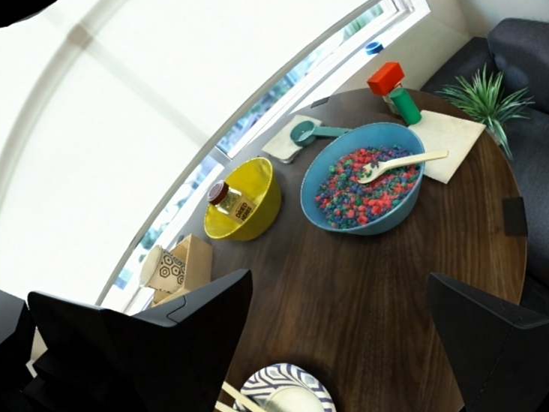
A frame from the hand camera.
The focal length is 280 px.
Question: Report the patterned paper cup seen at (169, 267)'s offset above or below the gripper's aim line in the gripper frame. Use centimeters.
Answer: 15.2 centimeters down

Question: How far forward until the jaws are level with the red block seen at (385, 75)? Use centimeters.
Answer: around 34.5 centimeters

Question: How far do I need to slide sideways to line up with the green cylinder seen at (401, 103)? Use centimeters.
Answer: 11.5 centimeters to the right

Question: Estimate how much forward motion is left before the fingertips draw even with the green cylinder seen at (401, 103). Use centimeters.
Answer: around 33.8 centimeters

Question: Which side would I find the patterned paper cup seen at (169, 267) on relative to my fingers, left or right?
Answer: left

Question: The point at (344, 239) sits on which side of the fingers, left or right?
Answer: right

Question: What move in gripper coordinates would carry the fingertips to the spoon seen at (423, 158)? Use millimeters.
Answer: 103 millimeters to the right; 42 millimeters up; 201 millimeters forward

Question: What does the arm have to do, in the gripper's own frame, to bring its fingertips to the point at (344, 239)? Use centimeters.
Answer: 2.3 centimeters to the right; 7.8 centimeters down; 26.7 centimeters forward

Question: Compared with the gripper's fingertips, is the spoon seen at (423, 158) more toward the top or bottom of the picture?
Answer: top

